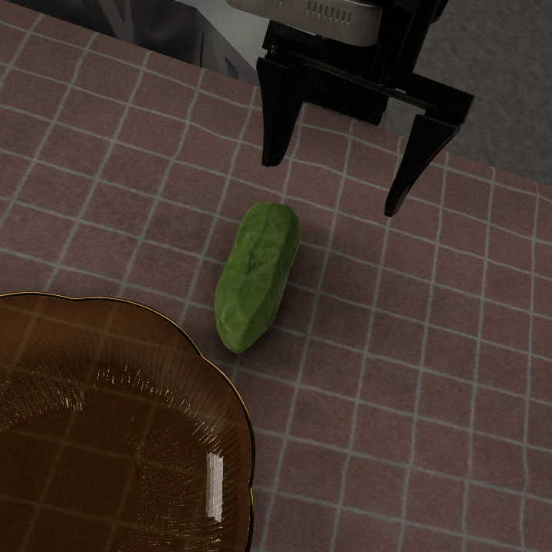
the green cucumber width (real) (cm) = 5
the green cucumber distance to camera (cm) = 47
